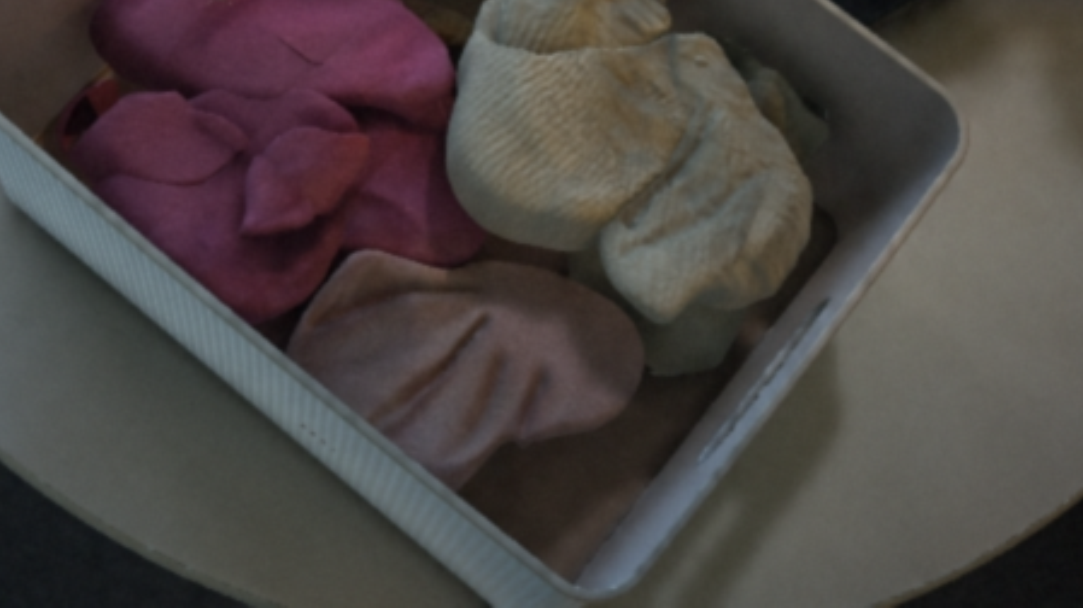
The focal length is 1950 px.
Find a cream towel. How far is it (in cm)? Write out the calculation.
Pixel: (719, 203)
Edges: (485, 0), (795, 267)
Size in pixels = √((795 - 485)² + (267 - 0)²) = 409 px
Actual size ≈ 19.1 cm
Distance = focal length · actual size / size in pixels = 1950 · 19.1 / 409 = 91.1 cm
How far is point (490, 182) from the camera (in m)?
0.881
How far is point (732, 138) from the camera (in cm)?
90.9
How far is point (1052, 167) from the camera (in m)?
1.050
